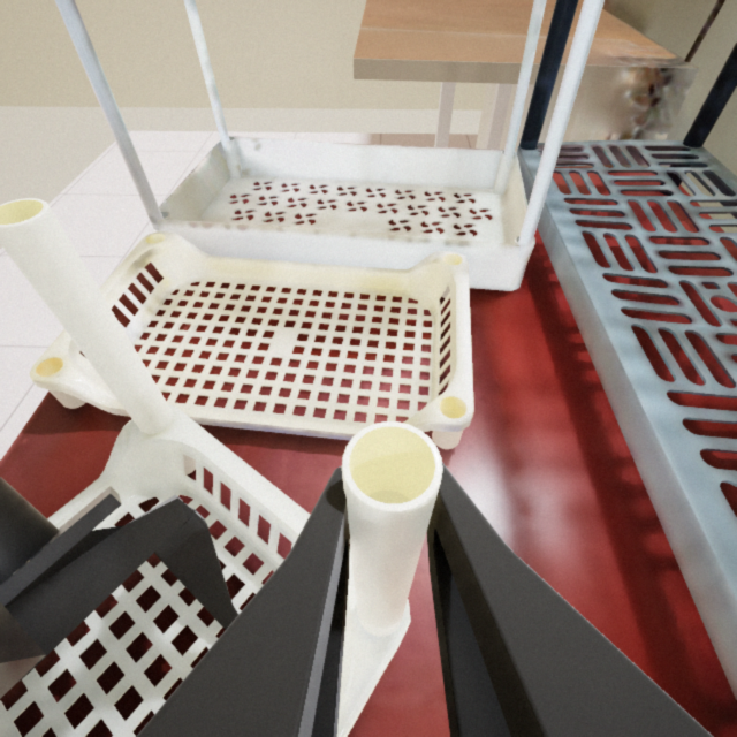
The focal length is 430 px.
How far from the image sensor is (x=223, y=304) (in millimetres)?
394

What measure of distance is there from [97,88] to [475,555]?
420 mm

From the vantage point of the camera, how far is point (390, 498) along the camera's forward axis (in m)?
0.111

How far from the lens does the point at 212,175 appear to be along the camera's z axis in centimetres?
51.5

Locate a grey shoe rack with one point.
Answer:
(623, 379)

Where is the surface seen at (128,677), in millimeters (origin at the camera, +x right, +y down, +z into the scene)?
(-112, 144, 198)

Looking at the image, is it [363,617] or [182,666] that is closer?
[363,617]

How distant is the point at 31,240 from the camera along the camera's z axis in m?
0.148

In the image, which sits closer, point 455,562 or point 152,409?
point 455,562

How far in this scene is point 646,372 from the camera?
265 millimetres

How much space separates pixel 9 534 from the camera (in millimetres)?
150

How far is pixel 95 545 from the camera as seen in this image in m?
0.154

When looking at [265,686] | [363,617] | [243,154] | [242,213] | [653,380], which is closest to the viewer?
[265,686]

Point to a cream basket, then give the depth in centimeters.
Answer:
(443, 408), 28.1 centimeters

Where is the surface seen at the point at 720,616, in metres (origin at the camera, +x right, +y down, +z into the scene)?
(0.154, 0.109, 0.187)

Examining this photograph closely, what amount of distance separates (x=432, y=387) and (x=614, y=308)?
0.467 ft

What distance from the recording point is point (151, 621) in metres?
0.213

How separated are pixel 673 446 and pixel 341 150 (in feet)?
1.559

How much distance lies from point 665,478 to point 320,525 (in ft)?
0.734
